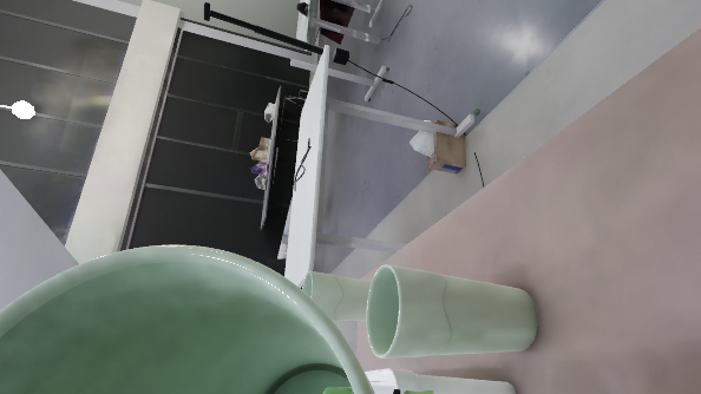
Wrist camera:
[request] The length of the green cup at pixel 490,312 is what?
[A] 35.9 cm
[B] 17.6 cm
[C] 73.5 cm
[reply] [B]
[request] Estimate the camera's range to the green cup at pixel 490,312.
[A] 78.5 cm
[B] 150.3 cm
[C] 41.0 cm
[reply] [C]
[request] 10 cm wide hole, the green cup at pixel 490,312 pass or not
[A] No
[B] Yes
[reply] [B]
